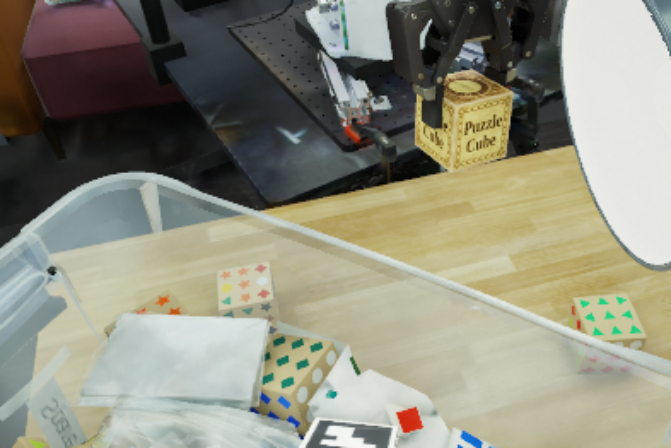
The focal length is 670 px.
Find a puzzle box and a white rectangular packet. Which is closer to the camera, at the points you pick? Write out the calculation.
Puzzle box: at (480, 100), depth ≈ 53.5 cm
White rectangular packet: at (227, 347), depth ≈ 47.7 cm
Depths: 47.7 < 53.5
Answer: white rectangular packet
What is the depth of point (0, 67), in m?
1.900
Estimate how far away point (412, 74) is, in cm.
50.7
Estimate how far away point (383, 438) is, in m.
0.413
